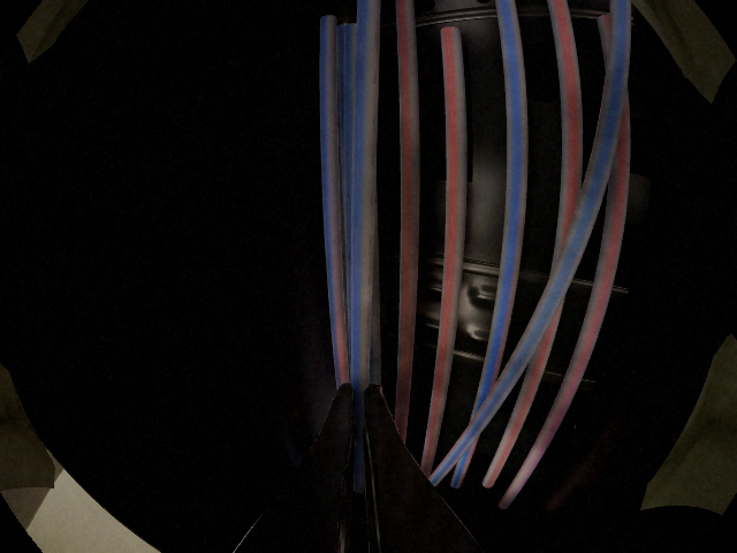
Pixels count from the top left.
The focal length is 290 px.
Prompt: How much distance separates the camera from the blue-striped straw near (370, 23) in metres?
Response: 0.050 m

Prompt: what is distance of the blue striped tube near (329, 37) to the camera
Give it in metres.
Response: 0.072 m

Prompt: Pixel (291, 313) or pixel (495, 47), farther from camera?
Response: pixel (291, 313)

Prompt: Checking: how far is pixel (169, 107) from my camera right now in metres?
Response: 0.042 m

